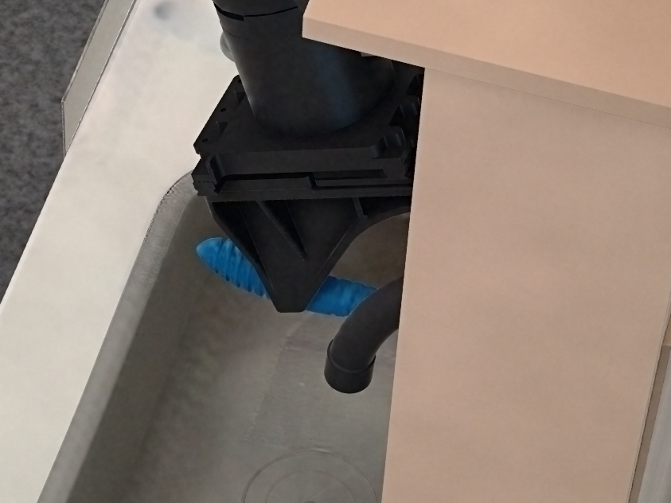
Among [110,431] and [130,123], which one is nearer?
[110,431]

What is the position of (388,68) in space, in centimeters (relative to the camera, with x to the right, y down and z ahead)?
(2.0, -7.0, 124.0)

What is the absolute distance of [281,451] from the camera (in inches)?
53.53

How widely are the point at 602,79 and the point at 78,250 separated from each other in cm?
51.9

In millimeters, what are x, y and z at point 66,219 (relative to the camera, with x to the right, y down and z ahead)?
(-112, -13, 1347)

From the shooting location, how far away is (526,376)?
0.977 m

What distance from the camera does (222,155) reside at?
1.240m

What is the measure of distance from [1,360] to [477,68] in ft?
1.596

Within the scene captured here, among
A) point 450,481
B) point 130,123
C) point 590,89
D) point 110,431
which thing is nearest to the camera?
point 590,89

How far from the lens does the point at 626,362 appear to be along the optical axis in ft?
3.141

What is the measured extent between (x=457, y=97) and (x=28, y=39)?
4.723 ft

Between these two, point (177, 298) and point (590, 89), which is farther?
point (177, 298)

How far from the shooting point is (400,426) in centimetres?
101.7

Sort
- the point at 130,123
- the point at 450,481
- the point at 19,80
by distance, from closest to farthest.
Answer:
the point at 450,481, the point at 130,123, the point at 19,80

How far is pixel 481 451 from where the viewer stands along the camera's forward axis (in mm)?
1015

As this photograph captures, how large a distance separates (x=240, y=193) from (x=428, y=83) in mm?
379

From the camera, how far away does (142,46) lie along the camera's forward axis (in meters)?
1.406

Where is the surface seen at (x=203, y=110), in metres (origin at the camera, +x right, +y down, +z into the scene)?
(-0.057, -0.061, 1.386)

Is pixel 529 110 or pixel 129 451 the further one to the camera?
pixel 129 451

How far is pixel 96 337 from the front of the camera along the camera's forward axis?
4.304 ft

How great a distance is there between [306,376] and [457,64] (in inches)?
21.16

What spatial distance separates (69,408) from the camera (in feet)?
4.233

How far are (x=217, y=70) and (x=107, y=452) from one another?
0.194m
